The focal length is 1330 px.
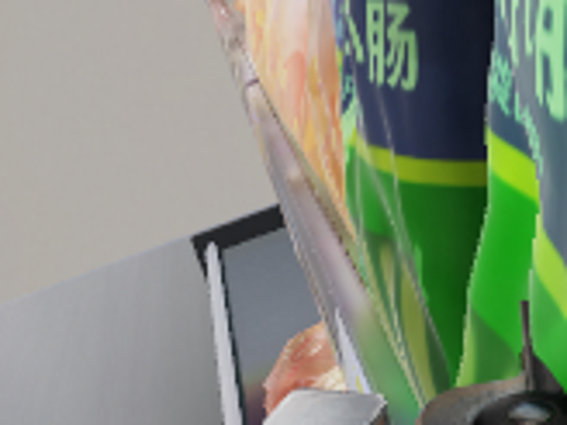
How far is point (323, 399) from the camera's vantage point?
12.2cm

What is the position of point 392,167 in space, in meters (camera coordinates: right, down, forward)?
(0.021, -0.009, 0.259)

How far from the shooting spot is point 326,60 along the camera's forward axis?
0.517 m

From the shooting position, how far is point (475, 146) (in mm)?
237

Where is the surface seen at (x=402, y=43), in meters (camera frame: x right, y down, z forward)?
(0.022, -0.031, 0.244)

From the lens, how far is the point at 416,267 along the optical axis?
0.255 m

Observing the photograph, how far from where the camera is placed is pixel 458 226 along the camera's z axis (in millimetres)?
244

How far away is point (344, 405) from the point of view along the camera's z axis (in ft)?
0.395

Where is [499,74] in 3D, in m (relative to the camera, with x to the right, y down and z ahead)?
(0.026, -0.017, 0.158)

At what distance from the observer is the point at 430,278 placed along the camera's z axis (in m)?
0.252

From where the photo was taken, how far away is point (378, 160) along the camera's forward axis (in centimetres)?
26.5

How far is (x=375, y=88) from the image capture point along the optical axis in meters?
0.258

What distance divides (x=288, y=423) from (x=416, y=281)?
5.54 inches
